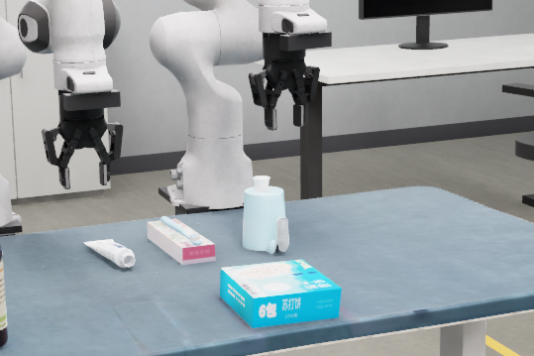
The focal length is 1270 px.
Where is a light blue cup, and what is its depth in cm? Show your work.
Pixel: (266, 226)
Opposite edges: (266, 191), (266, 250)
Apparent size = 250 - 191 = 59 px
Physical size: about 10.5 cm
Distance from the camera = focal length * physical size / apparent size = 1270 * 10.5 / 59 = 226.0 cm
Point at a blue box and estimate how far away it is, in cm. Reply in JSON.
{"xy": [316, 299], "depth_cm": 186.0}
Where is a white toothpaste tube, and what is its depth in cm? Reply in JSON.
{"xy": [125, 258], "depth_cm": 216.4}
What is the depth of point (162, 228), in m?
2.29
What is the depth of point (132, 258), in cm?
216.0
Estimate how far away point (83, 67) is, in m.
2.07
